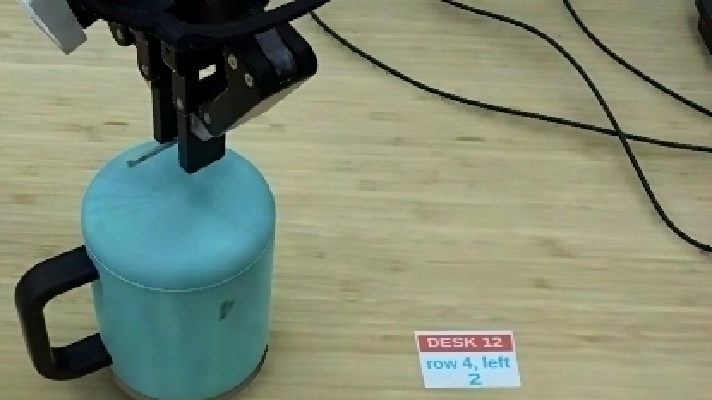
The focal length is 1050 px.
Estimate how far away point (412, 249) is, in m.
0.616
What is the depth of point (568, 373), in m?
0.566
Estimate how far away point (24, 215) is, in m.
0.621
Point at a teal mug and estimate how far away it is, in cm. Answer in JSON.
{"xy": [146, 273], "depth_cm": 45.6}
